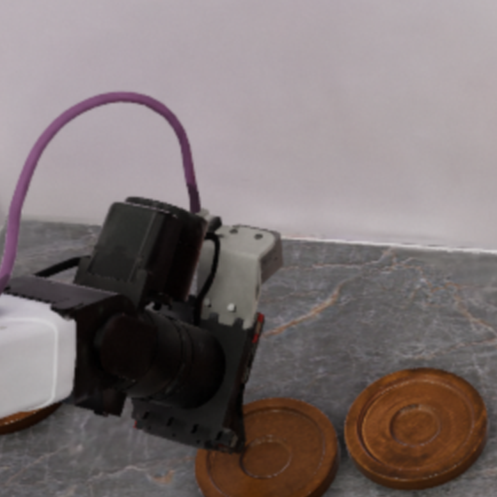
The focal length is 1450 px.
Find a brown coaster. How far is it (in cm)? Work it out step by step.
Pixel: (428, 430)
Opposite edges: (344, 428), (488, 428)
Size in the image = 488 − 344 = 144 px
Real size ≈ 11.1 cm
Distance = focal length × real size / size in the image = 1450 × 11.1 / 144 = 111.8 cm
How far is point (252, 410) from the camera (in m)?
1.13
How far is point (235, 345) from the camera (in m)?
1.00
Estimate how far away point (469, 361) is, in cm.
116.3
